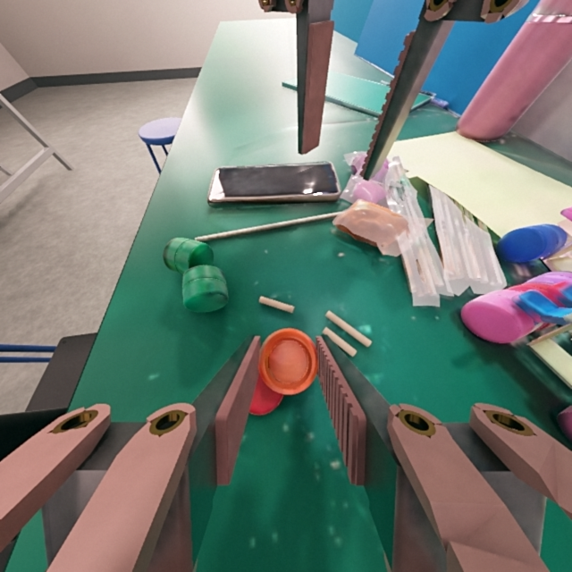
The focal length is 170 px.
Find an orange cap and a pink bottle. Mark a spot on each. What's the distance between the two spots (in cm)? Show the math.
Orange cap: at (288, 361), depth ≈ 10.5 cm
Pink bottle: at (512, 83), depth ≈ 23.6 cm
Gap in the image plane ≈ 44.5 cm
Depth gap = 23.6 − 10.5 = 13.1 cm
Distance = √(gap in the image plane² + depth gap²) = √(44.5² + 13.1²) = 46.4 cm
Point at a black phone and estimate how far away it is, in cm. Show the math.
Location: (288, 188)
Edges: (209, 187), (339, 181)
Span in the image = √((339 − 209)² + (187 − 181)²) = 130 px
Physical span ≈ 16.6 cm
Distance from the camera = focal length × physical span ÷ span in the image = 170 × 16.6 ÷ 130 = 21.7 cm
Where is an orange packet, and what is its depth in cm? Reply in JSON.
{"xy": [370, 230], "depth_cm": 16.1}
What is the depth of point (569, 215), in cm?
13.2
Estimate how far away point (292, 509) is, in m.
0.092
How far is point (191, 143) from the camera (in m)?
0.301
